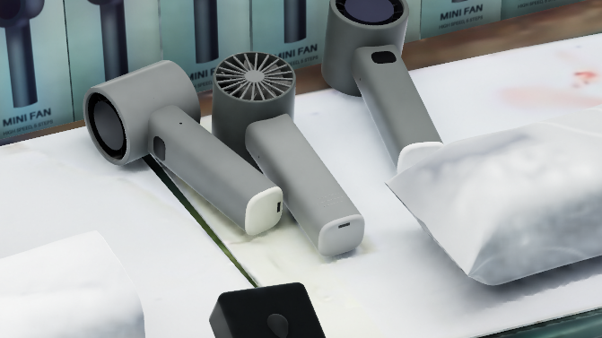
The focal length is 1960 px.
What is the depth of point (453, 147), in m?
1.226
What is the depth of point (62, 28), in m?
1.353
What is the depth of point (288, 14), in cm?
142.2
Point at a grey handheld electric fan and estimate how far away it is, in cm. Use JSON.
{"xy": [362, 61], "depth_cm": 136.0}
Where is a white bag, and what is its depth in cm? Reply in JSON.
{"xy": [529, 182], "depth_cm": 119.0}
